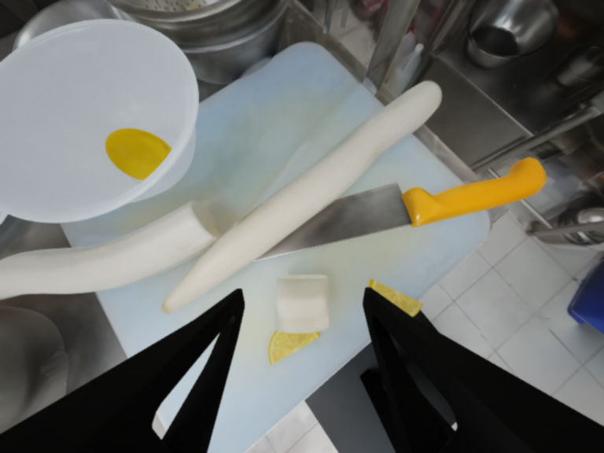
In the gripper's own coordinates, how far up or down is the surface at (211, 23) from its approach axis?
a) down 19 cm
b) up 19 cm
b

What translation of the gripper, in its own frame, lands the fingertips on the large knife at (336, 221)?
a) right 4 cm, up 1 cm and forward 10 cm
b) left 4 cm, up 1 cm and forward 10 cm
a

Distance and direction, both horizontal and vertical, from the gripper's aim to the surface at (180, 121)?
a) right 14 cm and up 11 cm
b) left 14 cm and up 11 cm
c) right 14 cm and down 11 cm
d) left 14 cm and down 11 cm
b

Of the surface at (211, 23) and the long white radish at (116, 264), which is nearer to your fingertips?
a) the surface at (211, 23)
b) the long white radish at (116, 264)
b

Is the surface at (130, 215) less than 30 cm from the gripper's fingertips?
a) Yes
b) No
a

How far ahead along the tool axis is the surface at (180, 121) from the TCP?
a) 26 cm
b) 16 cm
b

